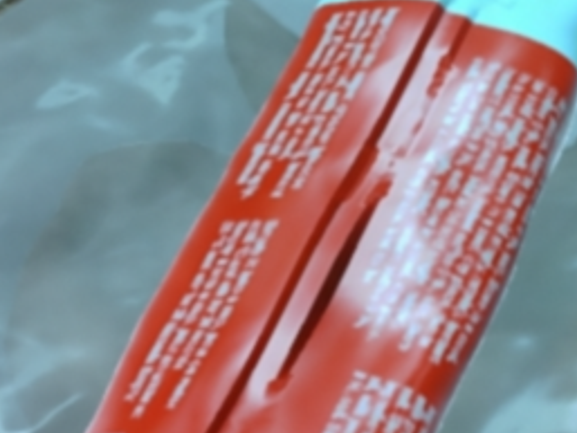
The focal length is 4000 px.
Question: Tell me the distance from the camera to the point at (113,429).
Answer: The point at (113,429) has a depth from the camera of 0.345m.

Question: Work out how far the point at (205,283) is from the camera's viewpoint.
Answer: The point at (205,283) appears at a camera distance of 0.358m.

Question: Estimate the camera's range to the point at (537,70).
Answer: The camera is separated from the point at (537,70) by 0.374m.

Question: Camera-to-point at (530,216) range?
Answer: The camera is separated from the point at (530,216) by 0.366m.

Question: What's the z-distance of the point at (389,115) from the camera?
Answer: Measured from the camera, the point at (389,115) is 0.370m away.

